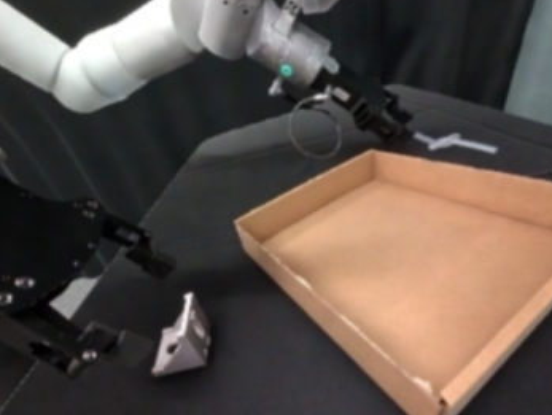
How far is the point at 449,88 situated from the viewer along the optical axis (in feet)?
2.77

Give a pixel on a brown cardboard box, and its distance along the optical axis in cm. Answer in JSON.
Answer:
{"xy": [414, 236], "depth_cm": 24.6}

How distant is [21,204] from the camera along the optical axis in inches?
4.80

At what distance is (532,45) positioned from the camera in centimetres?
72.1

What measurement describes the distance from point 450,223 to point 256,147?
1.428 ft

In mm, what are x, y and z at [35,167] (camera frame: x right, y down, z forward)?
(-1163, -180, 1123)

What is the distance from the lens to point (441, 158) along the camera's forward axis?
36.5 cm

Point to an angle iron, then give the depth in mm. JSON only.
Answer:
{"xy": [194, 337], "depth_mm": 164}

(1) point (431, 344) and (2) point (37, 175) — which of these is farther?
(2) point (37, 175)

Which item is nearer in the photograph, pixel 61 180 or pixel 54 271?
pixel 54 271

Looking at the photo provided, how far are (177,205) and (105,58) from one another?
23.0 cm

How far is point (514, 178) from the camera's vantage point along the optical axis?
23.3 cm

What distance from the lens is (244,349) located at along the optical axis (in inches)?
6.99

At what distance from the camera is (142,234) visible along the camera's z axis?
0.18 metres

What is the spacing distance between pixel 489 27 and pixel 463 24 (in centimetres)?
7.4

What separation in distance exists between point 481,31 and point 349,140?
54.0 cm

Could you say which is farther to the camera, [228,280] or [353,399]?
[228,280]

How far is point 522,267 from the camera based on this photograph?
198 mm

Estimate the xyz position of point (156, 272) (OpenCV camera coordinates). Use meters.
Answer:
(-0.093, 0.052, 0.182)

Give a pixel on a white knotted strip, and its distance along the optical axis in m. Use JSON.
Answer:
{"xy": [443, 143], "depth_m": 0.374}
